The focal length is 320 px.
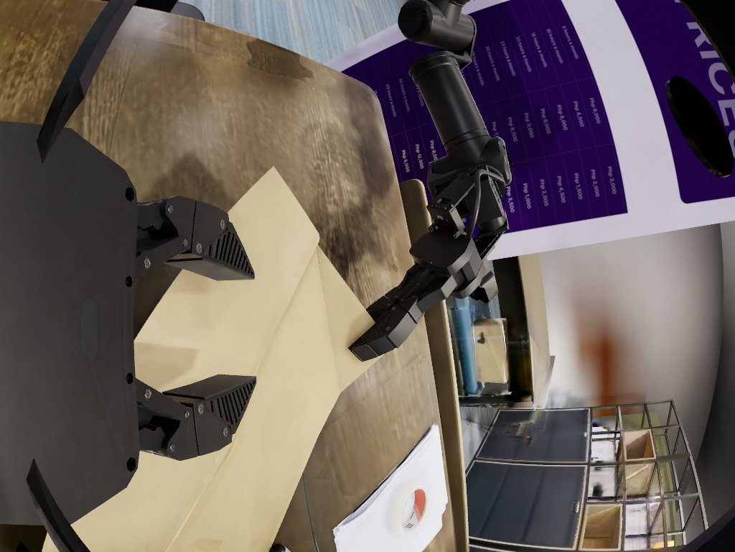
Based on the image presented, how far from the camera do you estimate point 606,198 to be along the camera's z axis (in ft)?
2.097

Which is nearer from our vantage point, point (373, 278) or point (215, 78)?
point (215, 78)

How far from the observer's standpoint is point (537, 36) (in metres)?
0.626

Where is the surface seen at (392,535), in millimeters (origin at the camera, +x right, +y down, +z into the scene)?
(43, 432, 421)

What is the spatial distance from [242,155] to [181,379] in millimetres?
237

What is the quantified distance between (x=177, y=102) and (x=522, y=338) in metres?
1.723

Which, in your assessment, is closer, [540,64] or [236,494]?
[236,494]

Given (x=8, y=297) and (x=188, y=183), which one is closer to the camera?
(x=8, y=297)

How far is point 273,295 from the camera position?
0.258 meters

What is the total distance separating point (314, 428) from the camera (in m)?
0.336

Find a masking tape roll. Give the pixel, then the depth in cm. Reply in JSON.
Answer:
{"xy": [415, 519], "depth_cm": 45.4}

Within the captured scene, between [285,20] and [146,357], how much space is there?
6.339 feet

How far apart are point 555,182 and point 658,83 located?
424 mm

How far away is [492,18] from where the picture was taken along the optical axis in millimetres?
676

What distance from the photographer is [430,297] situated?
0.360 metres

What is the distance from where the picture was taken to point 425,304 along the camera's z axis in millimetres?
362

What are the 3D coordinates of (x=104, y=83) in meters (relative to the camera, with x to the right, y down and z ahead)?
(-0.237, -0.174, 0.187)

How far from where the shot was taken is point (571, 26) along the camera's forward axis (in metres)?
0.564
